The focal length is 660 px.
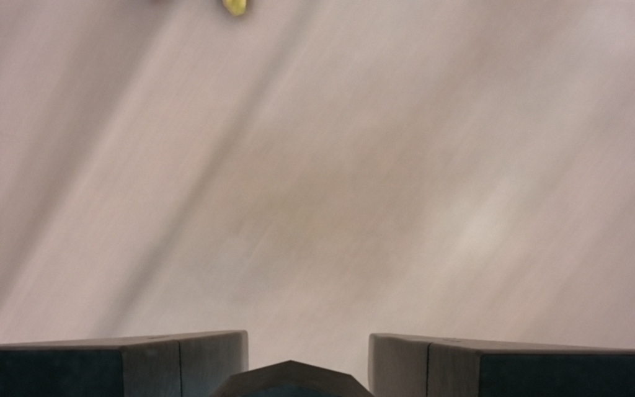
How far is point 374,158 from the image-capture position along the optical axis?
25.8 cm

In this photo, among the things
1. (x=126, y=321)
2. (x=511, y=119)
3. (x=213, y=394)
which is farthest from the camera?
(x=126, y=321)

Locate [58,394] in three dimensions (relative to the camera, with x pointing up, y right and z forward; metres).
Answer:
(-0.023, -0.030, 0.076)

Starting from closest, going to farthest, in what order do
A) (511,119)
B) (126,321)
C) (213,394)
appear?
1. (213,394)
2. (511,119)
3. (126,321)

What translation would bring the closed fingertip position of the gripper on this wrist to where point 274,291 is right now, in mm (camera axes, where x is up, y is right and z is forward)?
(-5, -16, 121)

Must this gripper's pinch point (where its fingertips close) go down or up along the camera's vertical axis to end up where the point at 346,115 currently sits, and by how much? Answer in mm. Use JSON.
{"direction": "up", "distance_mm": 66}

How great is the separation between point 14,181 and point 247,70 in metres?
0.106

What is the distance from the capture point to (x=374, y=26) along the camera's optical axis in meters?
0.250

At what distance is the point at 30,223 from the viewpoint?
0.884ft

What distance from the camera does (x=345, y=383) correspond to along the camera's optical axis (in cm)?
6.0

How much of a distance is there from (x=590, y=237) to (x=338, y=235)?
99mm

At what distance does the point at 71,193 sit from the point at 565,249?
200mm

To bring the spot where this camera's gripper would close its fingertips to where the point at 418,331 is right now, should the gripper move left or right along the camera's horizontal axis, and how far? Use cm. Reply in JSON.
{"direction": "right", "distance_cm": 4.3}

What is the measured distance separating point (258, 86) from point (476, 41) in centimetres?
8.5

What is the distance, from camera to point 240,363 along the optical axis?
0.132 m

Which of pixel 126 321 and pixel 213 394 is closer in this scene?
pixel 213 394

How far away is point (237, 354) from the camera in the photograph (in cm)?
12.9

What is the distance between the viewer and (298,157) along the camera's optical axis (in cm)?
26.0

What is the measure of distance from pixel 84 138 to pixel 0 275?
69 millimetres

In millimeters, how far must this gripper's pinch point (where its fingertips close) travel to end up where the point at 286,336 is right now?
126

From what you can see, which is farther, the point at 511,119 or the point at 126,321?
the point at 126,321

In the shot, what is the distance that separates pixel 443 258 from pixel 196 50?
127mm

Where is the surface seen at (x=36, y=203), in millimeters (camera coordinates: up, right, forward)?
(-2, -115, 268)

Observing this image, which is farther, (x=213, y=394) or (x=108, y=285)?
(x=108, y=285)

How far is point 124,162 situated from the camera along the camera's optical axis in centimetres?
26.3

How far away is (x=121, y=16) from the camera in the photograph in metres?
0.254

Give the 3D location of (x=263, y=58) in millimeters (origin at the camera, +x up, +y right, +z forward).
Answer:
(54, -21, 254)
